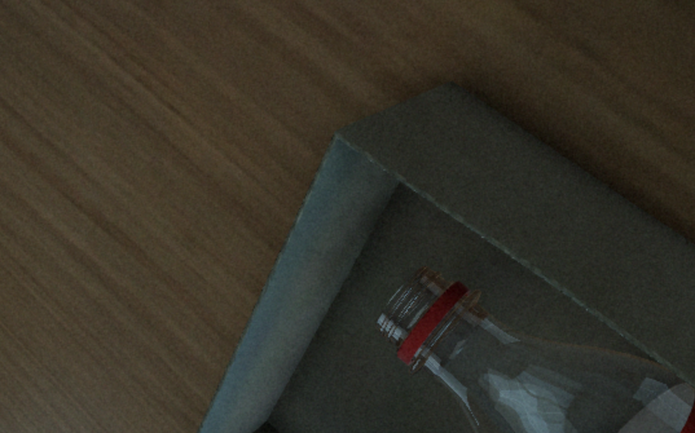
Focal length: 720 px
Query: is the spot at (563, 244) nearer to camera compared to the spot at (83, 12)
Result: Yes
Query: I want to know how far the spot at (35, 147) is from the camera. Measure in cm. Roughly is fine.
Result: ~36 centimeters
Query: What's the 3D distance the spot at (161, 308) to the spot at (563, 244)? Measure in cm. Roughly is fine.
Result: ~23 centimeters
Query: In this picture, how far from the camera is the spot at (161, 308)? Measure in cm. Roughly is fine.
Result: ~35 centimeters
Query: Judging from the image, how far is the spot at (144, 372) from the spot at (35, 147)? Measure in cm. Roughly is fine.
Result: ~13 centimeters
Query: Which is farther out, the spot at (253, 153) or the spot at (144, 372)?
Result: The spot at (144, 372)
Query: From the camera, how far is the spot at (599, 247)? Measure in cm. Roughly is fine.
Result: ~18 centimeters
